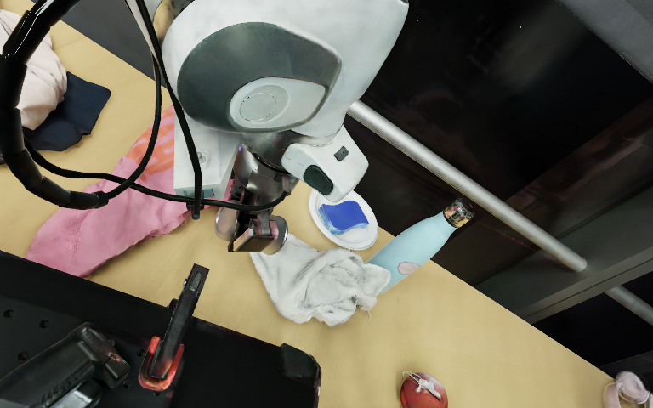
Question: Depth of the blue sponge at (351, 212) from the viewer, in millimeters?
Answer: The range from the camera to the blue sponge at (351, 212) is 830 mm.

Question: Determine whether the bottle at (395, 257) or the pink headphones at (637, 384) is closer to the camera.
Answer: Of the bottle at (395, 257) and the pink headphones at (637, 384), the one in front from the camera's view is the bottle.

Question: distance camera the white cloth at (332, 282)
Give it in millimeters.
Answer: The estimated depth of the white cloth at (332, 282) from the camera is 672 mm.

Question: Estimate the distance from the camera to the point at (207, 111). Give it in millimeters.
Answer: The camera depth at the point at (207, 111) is 240 mm.

